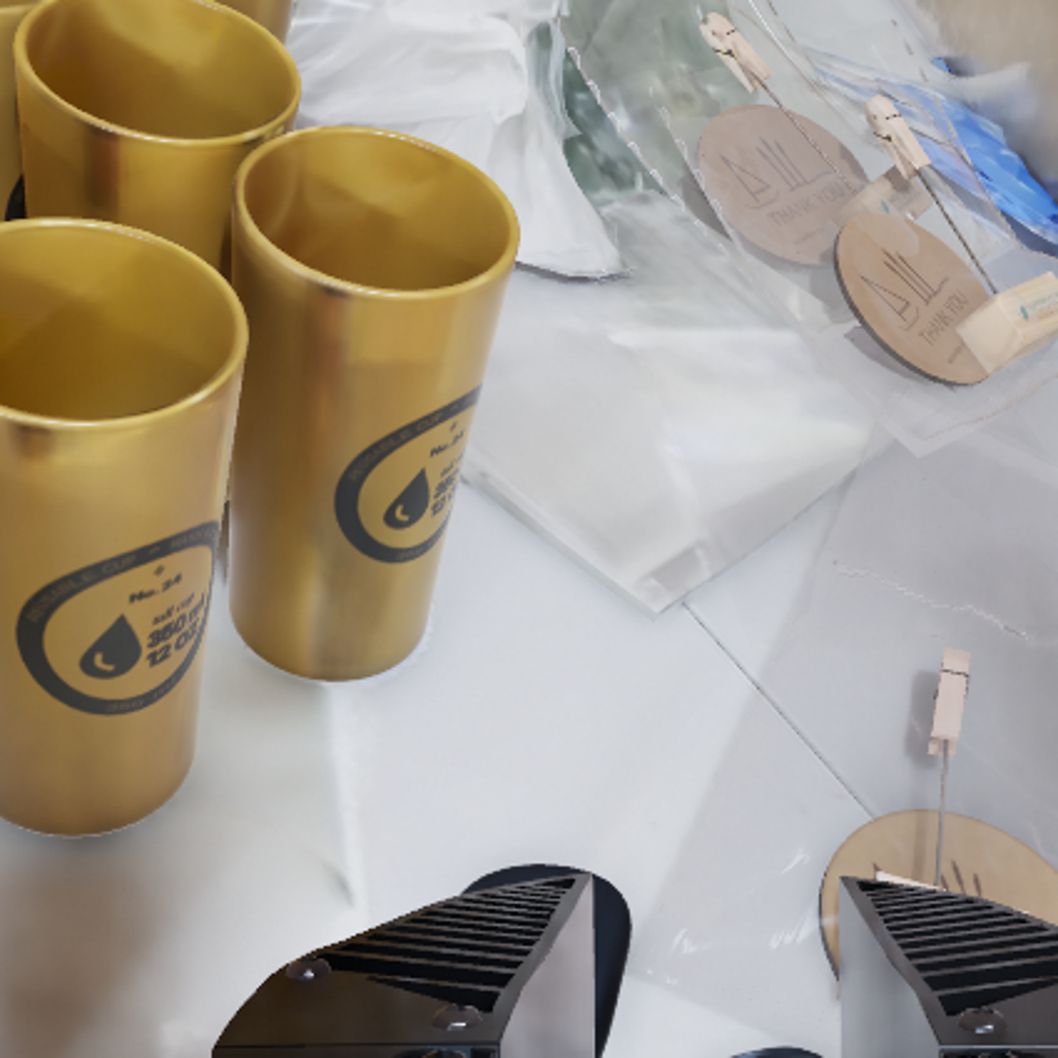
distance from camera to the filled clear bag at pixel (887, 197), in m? Around 0.651 m
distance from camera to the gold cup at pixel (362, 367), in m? Around 0.380 m
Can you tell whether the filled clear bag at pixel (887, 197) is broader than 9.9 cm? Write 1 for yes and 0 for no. 1
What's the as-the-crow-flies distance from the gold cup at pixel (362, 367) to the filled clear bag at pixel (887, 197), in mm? Around 319 mm
